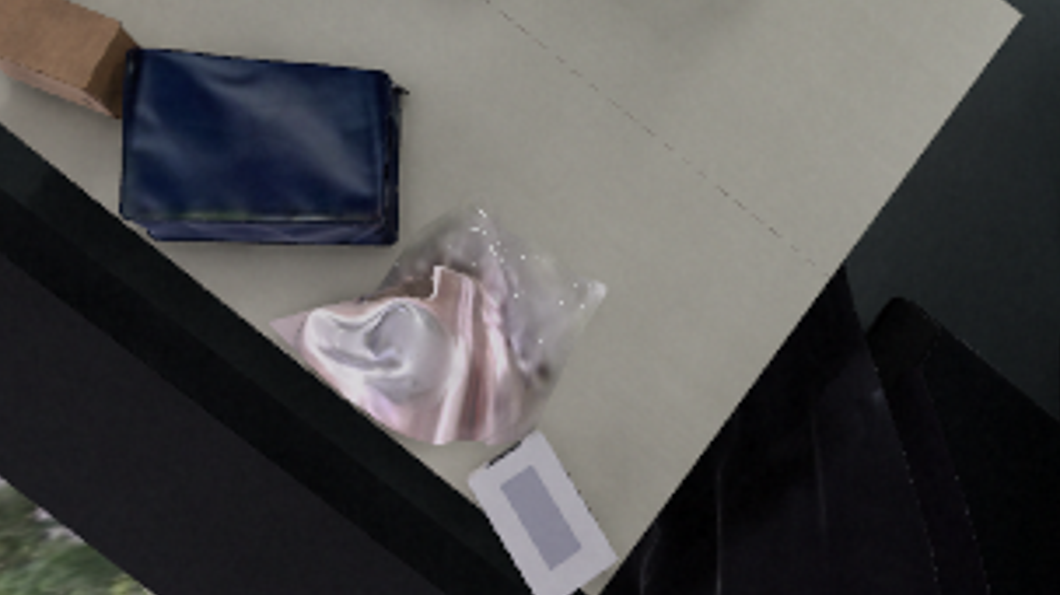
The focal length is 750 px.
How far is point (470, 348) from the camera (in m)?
0.661
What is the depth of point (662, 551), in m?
0.805
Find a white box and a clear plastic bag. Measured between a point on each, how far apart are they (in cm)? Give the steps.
White box: pixel (530, 488), depth ≈ 62.9 cm
Clear plastic bag: pixel (484, 323), depth ≈ 68.6 cm
Difference in the image plane ≈ 14.1 cm
Depth difference = 68.6 − 62.9 = 5.7 cm
Total distance = √(difference in the image plane² + depth difference²) = √(14.1² + 5.7²) = 15.2 cm
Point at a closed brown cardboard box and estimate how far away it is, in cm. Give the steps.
Position in the image: (78, 36)
Opposite edges: (38, 86), (71, 4)
Apparent span = √((71 − 38)² + (86 − 4)²) = 88 px
True span ≈ 7.6 cm
Depth = focal length × true span / apparent span = 750 × 7.6 / 88 = 64.8 cm
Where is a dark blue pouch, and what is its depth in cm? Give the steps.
Position in the image: (239, 169)
Opposite edges: (254, 244), (267, 60)
Apparent span = √((267 − 254)² + (244 − 60)²) = 184 px
True span ≈ 16.4 cm
Depth = focal length × true span / apparent span = 750 × 16.4 / 184 = 66.8 cm
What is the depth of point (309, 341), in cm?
65.2
